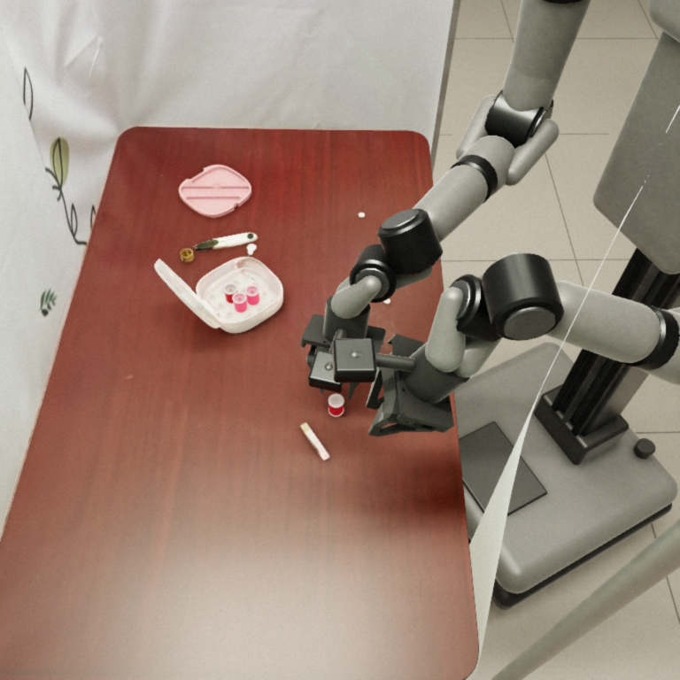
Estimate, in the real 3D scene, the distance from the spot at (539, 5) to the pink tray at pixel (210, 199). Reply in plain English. Measured in 3D, the distance from the spot at (539, 5) to the pink tray at pixel (210, 199) is 652 millimeters.
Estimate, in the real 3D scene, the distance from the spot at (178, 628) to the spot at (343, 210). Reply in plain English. Measured in 3D, the distance from the spot at (178, 628) to the spot at (343, 210) is 730 millimeters.
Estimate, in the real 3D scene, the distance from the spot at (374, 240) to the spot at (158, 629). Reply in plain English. Measured in 3D, the distance from the spot at (374, 240) to the spot at (158, 629) is 689 millimeters.
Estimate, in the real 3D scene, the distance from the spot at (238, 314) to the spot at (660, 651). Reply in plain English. Measured in 3D, the distance from the spot at (238, 314) to the spot at (660, 651) is 1198 millimeters.
